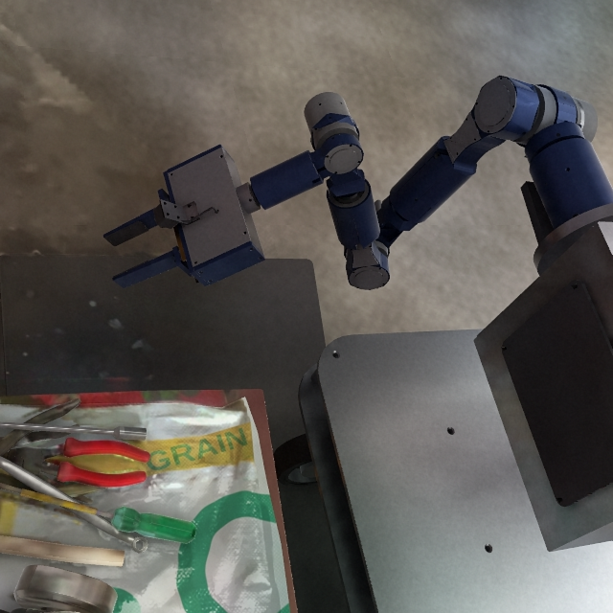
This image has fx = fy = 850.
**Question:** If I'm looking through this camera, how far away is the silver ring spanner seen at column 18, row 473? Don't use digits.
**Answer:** One thousand thirty-six millimetres

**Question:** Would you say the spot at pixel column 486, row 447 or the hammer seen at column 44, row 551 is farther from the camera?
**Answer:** The spot at pixel column 486, row 447

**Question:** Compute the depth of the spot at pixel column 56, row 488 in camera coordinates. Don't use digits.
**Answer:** One thousand fifty millimetres

